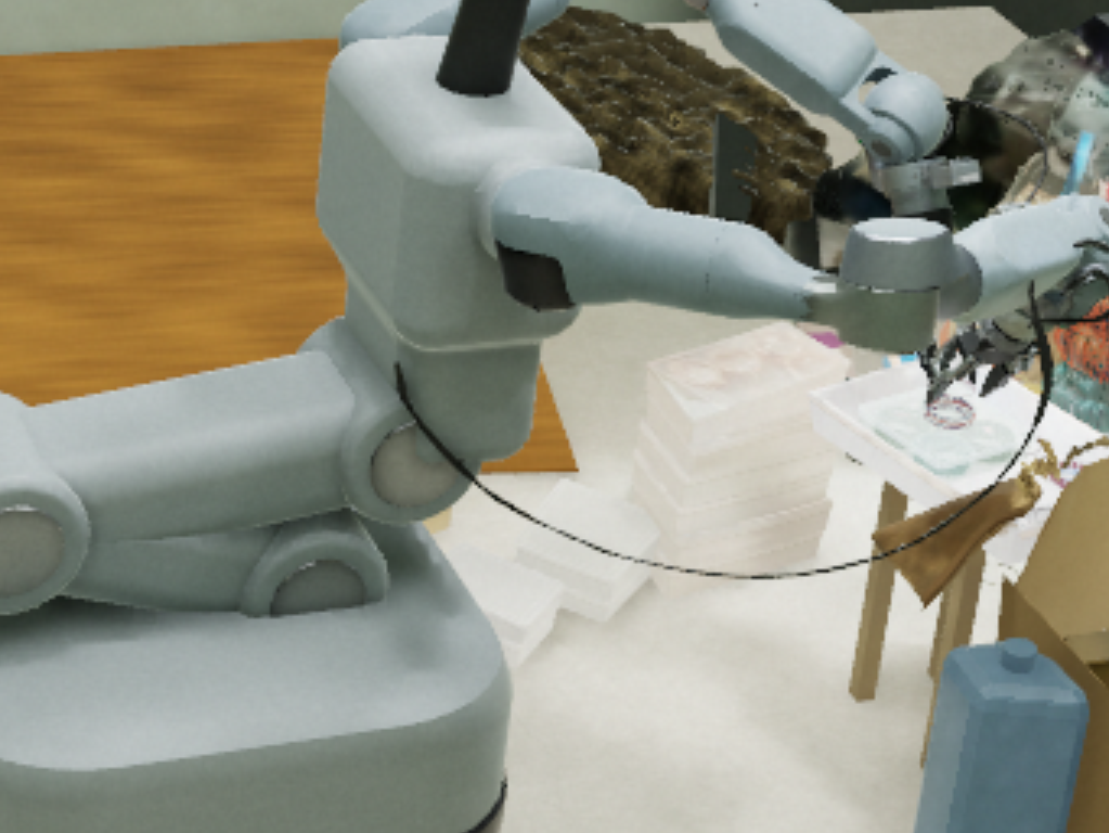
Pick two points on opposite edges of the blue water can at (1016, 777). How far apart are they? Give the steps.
Actual size ~ 15.6 cm
Opposite edges: (926, 761), (1072, 788)
Apparent size = sqrt((1072 - 926)**2 + (788 - 761)**2) = 148 px
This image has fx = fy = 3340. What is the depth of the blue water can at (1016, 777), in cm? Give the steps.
Depth = focal length * actual size / apparent size = 3340 * 15.6 / 148 = 352.1 cm
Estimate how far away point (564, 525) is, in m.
3.982
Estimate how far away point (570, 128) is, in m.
3.227
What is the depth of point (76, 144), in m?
4.860
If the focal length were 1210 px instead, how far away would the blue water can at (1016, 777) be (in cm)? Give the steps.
Depth = focal length * actual size / apparent size = 1210 * 15.6 / 148 = 127.5 cm
